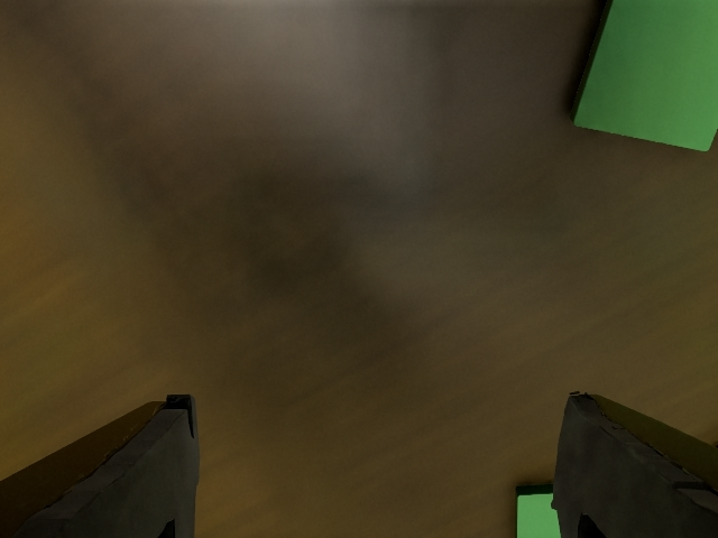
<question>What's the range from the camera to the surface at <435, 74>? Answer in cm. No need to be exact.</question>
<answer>Approx. 14 cm</answer>
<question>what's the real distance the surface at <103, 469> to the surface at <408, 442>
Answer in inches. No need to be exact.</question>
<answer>Approx. 5 in</answer>
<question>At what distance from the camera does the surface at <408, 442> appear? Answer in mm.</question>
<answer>Approx. 174 mm</answer>
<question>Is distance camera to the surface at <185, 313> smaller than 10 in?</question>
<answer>Yes</answer>
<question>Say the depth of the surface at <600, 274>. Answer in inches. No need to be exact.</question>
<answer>Approx. 6 in</answer>
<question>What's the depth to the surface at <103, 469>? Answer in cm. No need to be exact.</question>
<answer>Approx. 6 cm</answer>
